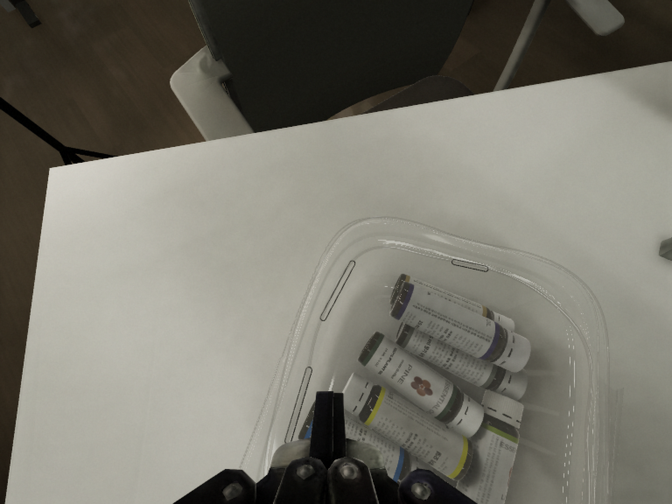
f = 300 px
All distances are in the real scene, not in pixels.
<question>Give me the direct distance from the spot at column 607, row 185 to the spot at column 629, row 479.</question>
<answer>0.210 metres</answer>
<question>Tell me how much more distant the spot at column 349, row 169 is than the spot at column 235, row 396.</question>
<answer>0.057 metres</answer>
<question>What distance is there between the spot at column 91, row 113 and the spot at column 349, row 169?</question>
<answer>1.478 metres</answer>
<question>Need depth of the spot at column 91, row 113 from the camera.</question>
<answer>1.230 metres</answer>
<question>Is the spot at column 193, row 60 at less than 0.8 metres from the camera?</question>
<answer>yes</answer>
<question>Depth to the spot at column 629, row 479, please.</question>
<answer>0.185 metres</answer>
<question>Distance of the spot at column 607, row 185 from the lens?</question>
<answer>0.251 metres</answer>
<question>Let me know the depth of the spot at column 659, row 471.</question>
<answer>0.186 metres</answer>
